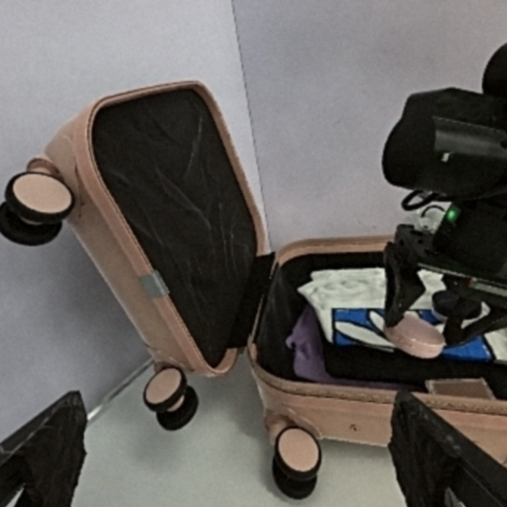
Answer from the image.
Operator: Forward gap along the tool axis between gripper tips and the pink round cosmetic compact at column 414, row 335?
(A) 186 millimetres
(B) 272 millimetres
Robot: A
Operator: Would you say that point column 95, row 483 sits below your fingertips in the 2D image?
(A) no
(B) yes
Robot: B
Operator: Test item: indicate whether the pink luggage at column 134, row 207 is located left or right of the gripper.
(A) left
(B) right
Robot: A
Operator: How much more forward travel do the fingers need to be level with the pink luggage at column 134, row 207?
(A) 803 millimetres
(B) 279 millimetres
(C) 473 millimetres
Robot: B
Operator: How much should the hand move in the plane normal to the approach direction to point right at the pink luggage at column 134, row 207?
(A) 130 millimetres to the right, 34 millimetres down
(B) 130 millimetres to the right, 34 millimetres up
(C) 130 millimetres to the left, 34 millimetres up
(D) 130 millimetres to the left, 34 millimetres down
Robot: D
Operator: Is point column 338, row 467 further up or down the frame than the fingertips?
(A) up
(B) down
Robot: B
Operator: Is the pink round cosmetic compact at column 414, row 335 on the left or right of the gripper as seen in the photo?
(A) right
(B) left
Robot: A
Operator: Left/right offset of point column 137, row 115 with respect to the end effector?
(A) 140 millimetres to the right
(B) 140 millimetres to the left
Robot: B
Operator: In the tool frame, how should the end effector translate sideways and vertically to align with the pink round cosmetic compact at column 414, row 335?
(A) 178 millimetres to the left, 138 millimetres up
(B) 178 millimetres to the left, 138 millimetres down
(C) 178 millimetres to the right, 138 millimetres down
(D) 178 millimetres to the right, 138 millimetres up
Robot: C
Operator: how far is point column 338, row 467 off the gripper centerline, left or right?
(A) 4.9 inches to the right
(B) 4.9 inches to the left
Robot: A
